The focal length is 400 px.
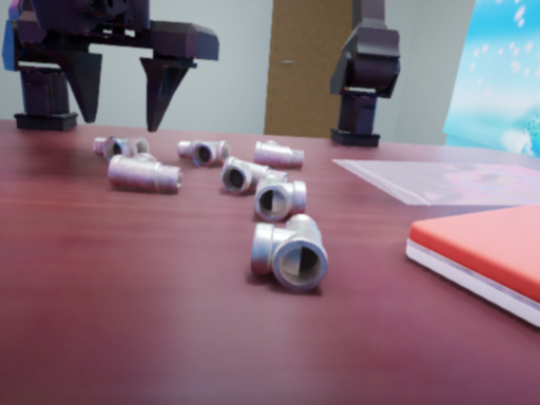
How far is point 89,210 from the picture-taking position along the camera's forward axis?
0.878 feet

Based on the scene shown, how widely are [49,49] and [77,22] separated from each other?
8.9 cm

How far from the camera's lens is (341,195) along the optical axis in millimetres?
350

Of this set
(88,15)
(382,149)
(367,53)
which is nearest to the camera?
(88,15)

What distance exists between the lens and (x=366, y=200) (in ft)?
1.116

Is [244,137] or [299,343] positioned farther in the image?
[244,137]

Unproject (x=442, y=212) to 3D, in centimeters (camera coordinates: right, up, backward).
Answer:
(14.1, -0.8, -32.5)

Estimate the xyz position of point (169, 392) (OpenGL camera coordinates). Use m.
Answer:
(-0.031, -0.058, -0.122)

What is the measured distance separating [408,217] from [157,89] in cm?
25.0

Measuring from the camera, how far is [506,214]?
258mm

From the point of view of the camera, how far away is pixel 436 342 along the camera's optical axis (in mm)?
157

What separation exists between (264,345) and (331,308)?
41 millimetres

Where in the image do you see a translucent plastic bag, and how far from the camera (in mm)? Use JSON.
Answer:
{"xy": [489, 184], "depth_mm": 429}

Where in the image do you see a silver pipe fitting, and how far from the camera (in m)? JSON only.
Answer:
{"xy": [211, 155], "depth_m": 0.405}

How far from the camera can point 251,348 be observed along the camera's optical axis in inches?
5.71

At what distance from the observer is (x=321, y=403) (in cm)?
12.3

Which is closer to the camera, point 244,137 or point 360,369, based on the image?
point 360,369

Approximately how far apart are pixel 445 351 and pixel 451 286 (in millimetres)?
59

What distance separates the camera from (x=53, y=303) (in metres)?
0.162
